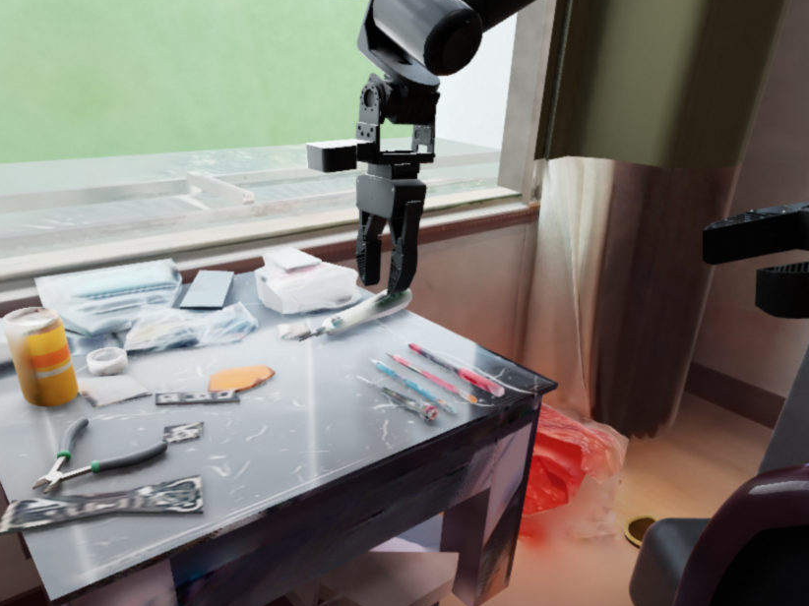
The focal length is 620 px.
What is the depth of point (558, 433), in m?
1.346
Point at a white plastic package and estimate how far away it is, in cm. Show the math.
Position in the image: (287, 290)
Edges: (257, 290), (356, 286)
Span in the image = √((356 − 257)² + (290 − 286)²) = 99 px
Physical span ≈ 14.7 cm
Depth = focal length × physical span / span in the image = 620 × 14.7 / 99 = 92.1 cm
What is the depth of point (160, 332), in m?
0.794
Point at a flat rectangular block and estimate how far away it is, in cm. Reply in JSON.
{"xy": [211, 290], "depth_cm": 92.1}
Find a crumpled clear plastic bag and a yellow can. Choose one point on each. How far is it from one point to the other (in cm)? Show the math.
Crumpled clear plastic bag: pixel (169, 334), depth ≈ 79.3 cm
Yellow can: pixel (34, 351), depth ≈ 62.4 cm
Difference in the image plane ≈ 8.2 cm
Depth difference = 79.3 − 62.4 = 16.9 cm
Straight-line distance = √(difference in the image plane² + depth difference²) = √(8.2² + 16.9²) = 18.8 cm
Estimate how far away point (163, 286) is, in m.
0.934
